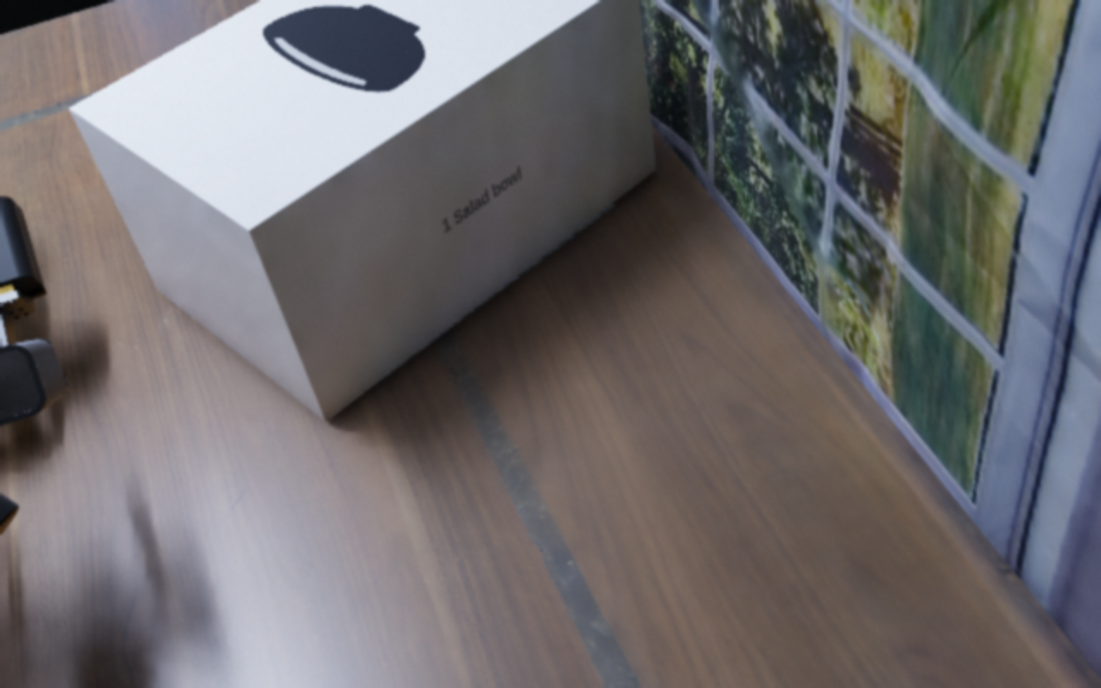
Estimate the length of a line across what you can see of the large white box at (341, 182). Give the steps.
Actual size: about 47.0 cm
Edge pixels: (156, 287), (640, 15)
Apparent size = sqrt((640 - 156)^2 + (287 - 15)^2) = 555 px
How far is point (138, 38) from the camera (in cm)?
147.9
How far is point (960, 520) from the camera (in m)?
0.840
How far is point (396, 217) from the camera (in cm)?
94.3
